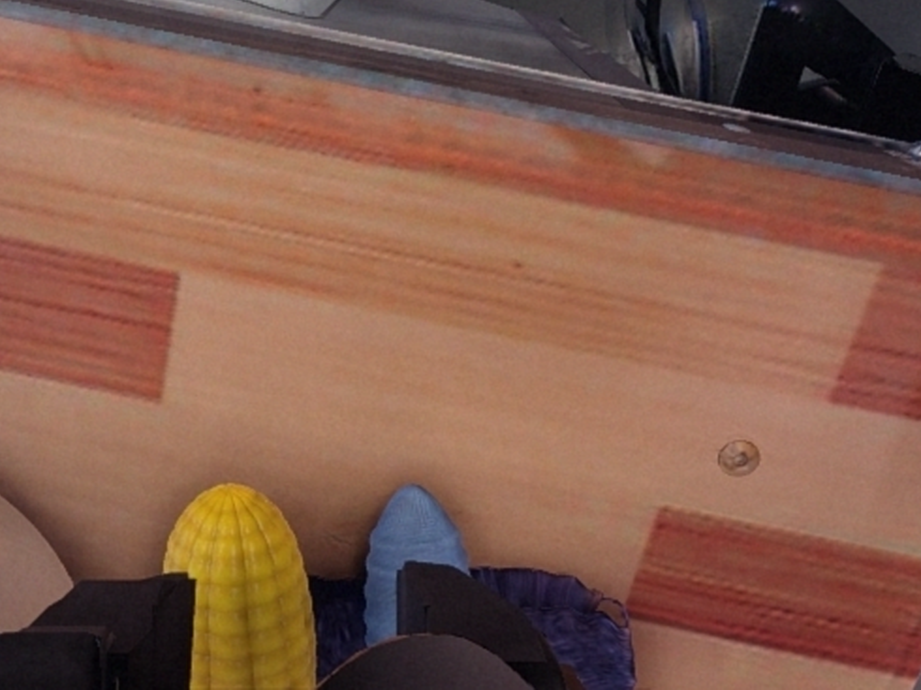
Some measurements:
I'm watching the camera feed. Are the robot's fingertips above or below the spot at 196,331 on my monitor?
below
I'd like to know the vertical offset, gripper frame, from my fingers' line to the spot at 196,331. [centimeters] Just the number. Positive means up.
4.8
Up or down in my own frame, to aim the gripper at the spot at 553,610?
down
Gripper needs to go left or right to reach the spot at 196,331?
left
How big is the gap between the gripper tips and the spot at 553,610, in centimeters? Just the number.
7.2
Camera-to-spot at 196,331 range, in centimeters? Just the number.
20.0
